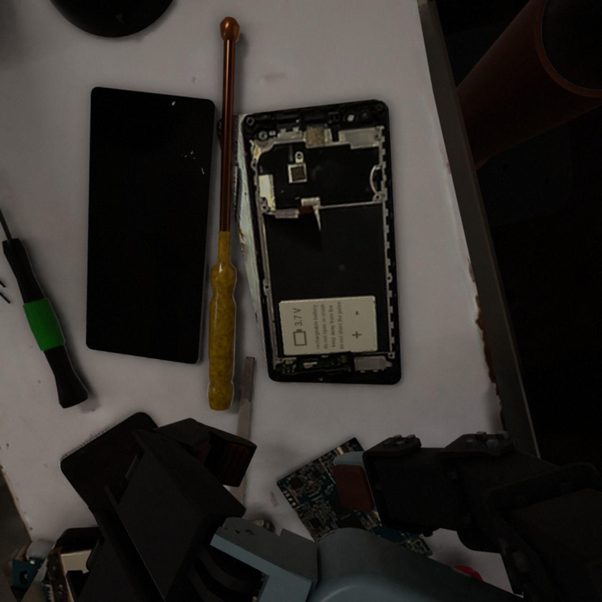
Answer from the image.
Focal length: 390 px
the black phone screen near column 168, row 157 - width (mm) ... 72
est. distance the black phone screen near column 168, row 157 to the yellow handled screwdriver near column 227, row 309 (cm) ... 9.0
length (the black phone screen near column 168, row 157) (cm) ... 14.9
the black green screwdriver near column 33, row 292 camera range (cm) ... 23.2
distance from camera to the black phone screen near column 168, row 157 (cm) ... 21.6
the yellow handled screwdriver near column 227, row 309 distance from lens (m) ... 0.218
